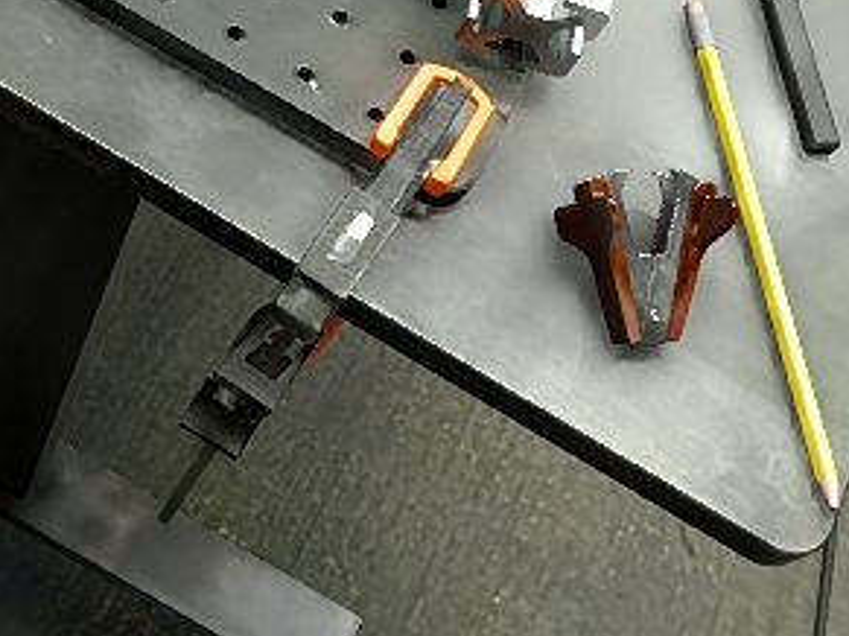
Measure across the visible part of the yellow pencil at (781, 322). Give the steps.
Actual size: about 18.6 cm
Edge pixels: (691, 1), (837, 517)
Size in pixels = sqrt((837 - 691)^2 + (517 - 1)^2) = 536 px
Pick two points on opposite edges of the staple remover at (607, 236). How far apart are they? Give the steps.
Actual size: about 5.0 cm
Edge pixels: (554, 211), (697, 279)
Size in pixels = sqrt((697 - 554)^2 + (279 - 211)^2) = 158 px
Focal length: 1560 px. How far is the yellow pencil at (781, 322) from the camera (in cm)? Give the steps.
Distance = focal length * actual size / size in pixels = 1560 * 18.6 / 536 = 54.1 cm
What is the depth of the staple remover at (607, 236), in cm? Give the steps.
Distance = focal length * actual size / size in pixels = 1560 * 5.0 / 158 = 49.4 cm
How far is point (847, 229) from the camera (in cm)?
54.2
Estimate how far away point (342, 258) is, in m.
0.431
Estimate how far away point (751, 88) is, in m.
0.554
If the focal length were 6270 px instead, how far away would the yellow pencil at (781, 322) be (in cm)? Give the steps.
Distance = focal length * actual size / size in pixels = 6270 * 18.6 / 536 = 217.6 cm
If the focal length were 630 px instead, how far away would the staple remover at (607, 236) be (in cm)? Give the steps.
Distance = focal length * actual size / size in pixels = 630 * 5.0 / 158 = 19.9 cm
